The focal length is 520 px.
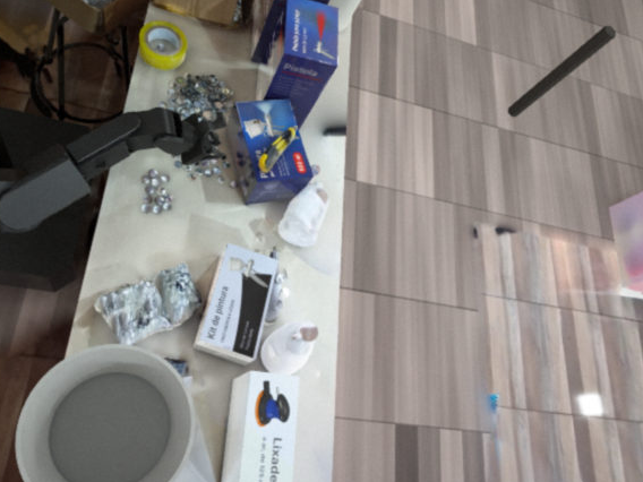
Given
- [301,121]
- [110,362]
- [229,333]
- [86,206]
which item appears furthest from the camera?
[86,206]

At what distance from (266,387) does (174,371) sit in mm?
200

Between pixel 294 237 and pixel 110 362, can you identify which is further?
pixel 294 237

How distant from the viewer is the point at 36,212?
0.955 metres

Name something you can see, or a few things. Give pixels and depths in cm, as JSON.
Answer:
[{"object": "white sander carton", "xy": [249, 480], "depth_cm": 93.0}, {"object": "white rounded container", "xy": [291, 337], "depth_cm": 102.4}, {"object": "dark blue box", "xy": [286, 77], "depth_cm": 122.5}, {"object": "grey bucket", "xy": [104, 441], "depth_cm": 101.1}]

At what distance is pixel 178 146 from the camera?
1089 millimetres

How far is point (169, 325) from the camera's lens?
1.083 meters

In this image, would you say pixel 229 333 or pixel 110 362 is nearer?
pixel 110 362

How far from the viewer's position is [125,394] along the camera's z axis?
1.052 meters

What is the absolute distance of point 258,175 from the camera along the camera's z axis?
1.190m

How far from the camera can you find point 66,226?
180.6cm

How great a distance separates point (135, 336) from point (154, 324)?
0.045 m

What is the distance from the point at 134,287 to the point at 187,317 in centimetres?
12.6

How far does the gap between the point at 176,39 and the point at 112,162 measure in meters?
0.481

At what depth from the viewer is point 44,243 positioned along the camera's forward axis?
176.1 centimetres

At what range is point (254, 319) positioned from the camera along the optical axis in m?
1.101

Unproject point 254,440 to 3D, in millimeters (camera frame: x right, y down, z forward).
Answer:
(-125, 367, 956)

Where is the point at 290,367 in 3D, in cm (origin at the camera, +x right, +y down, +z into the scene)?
(-6.8, 26.7, 110.2)
